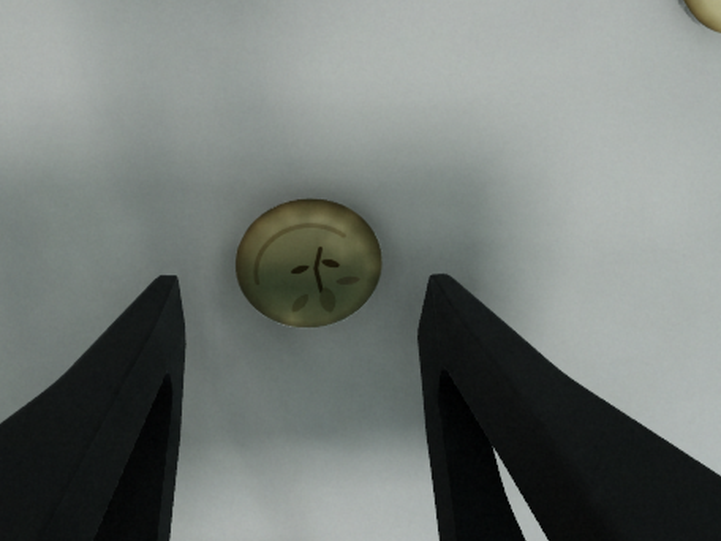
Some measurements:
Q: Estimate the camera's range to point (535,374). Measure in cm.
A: Somewhere near 6.5 cm.
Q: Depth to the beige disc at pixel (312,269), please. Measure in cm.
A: Roughly 10.1 cm from the viewpoint.
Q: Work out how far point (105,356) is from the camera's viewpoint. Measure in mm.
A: That's 64 mm.
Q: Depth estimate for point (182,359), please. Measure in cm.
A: The depth is 9.4 cm.
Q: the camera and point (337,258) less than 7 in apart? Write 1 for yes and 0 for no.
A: 1
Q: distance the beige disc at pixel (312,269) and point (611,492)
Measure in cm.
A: Just about 6.5 cm.
